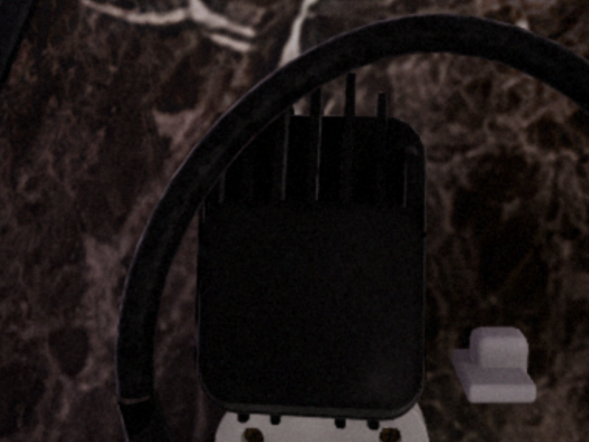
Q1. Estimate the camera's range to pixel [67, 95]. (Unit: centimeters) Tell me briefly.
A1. The distance between the lens and pixel [67, 95] is 26.7 centimeters.

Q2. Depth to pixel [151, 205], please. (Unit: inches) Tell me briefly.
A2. Pixel [151, 205] sits 9.9 inches from the camera.

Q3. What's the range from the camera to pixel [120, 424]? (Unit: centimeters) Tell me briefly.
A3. The estimated depth of pixel [120, 424] from the camera is 24.3 centimeters.

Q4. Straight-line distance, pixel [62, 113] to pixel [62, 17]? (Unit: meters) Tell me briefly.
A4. The straight-line distance between pixel [62, 113] and pixel [62, 17] is 0.036 meters.

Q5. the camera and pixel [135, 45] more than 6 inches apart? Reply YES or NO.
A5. YES.

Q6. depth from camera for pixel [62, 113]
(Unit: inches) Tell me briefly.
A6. The depth of pixel [62, 113] is 10.5 inches.

